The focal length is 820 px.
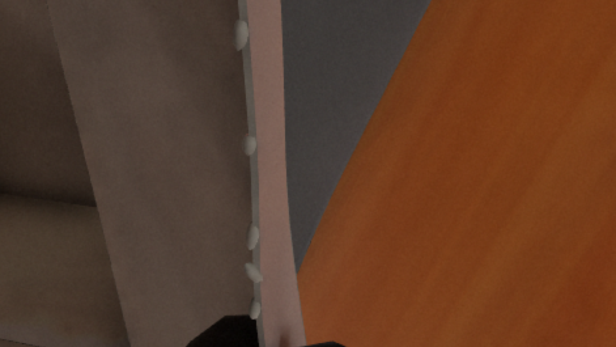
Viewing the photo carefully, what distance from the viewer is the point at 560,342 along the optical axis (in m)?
0.412

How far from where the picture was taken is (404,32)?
9.09 inches

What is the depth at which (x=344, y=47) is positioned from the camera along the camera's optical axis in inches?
8.79

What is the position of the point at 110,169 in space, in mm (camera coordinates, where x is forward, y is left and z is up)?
(108, 25, 1)

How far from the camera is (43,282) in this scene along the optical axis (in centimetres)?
16.0

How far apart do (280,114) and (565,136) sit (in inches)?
10.54

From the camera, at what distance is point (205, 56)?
0.070 m

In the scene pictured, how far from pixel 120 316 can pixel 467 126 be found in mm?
154

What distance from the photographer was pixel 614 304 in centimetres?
42.1

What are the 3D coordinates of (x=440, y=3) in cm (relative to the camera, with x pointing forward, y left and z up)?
(23.4, -3.9, 5.0)

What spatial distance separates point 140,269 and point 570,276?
0.301 metres

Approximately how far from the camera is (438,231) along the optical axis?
0.300 meters

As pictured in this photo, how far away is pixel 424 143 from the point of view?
0.876 feet

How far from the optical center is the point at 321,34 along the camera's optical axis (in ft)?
0.710

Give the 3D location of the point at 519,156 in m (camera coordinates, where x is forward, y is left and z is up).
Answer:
(0.299, -0.079, 0.006)
